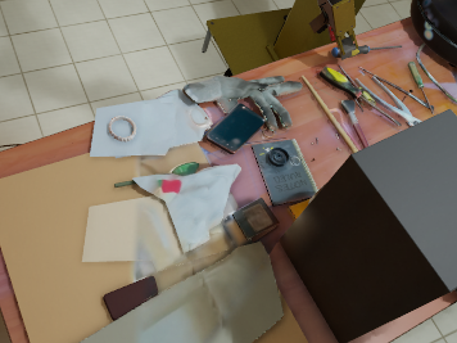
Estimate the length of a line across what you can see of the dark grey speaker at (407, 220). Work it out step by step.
Actual size ≈ 19.4 cm
Endpoints: (364, 147), (449, 292)
Apparent size = √((449 − 364)² + (292 − 147)²) = 168 px
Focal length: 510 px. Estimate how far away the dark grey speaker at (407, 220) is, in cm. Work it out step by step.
Distance from the camera = focal length × actual size / apparent size = 510 × 19.4 / 168 = 58.9 cm
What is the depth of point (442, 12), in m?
1.137
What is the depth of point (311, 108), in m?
1.058
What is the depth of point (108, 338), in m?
0.740
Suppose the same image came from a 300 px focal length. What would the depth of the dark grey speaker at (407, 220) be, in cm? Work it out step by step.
Distance from the camera = focal length × actual size / apparent size = 300 × 19.4 / 168 = 34.6 cm
